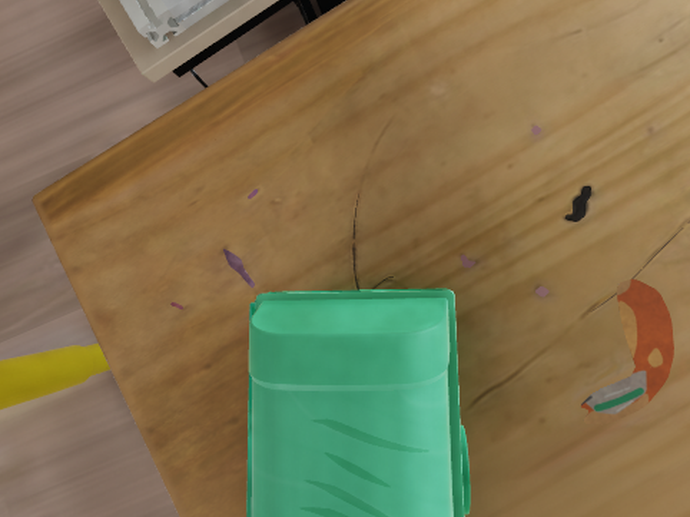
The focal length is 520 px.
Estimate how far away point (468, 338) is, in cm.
25.7
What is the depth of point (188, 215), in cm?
28.4
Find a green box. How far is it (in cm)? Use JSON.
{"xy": [315, 463], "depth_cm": 16.2}
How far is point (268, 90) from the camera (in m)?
0.289
